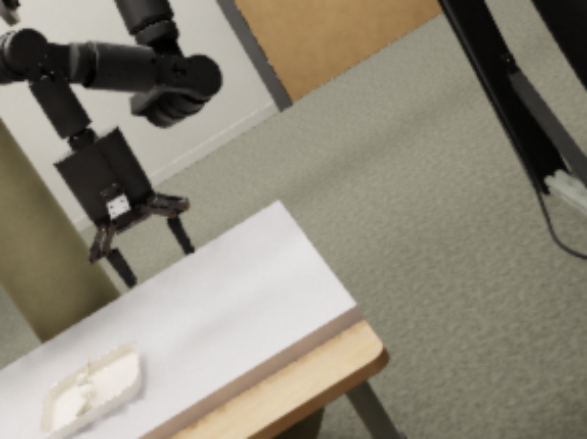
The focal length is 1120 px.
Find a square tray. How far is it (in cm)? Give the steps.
Pixel: (125, 372)
Edges: (41, 421), (139, 364)
Size in pixels = sqrt((139 - 41)^2 + (421 - 364)^2) = 113 px
True size: about 14.9 cm
Distance from the camera = focal length * true size / size in pixels = 1120 * 14.9 / 113 = 147.7 cm
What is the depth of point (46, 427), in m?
1.475
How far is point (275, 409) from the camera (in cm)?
127.1
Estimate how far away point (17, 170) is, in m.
1.779
